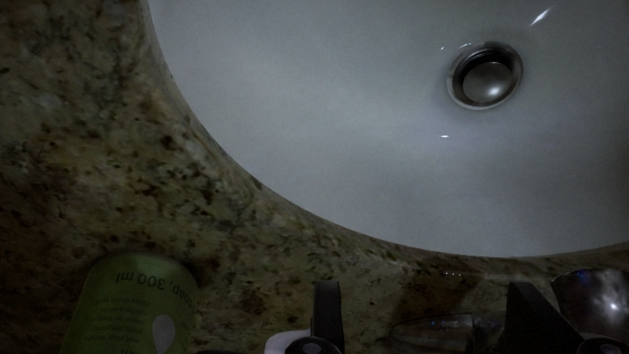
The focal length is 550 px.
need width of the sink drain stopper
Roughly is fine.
0.04 m.
